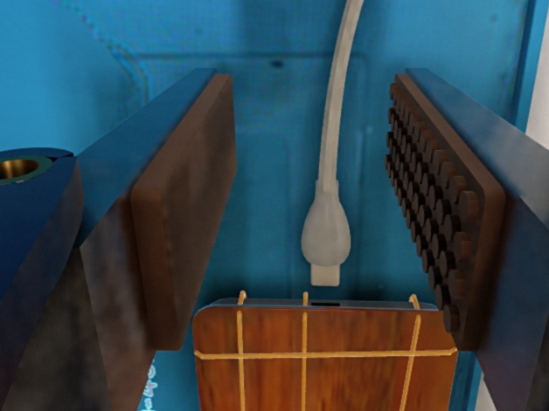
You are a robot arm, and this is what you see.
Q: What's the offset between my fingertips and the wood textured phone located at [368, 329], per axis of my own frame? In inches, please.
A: 0.7 to the right, 2.6 down, 0.7 forward
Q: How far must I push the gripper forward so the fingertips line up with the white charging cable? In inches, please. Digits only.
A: 1.0
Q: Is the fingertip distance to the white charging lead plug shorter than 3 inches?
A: Yes.
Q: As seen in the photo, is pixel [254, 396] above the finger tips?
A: No.
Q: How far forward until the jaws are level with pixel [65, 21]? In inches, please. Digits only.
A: 1.3
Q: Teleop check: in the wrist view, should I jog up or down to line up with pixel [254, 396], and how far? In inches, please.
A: 3.6 down
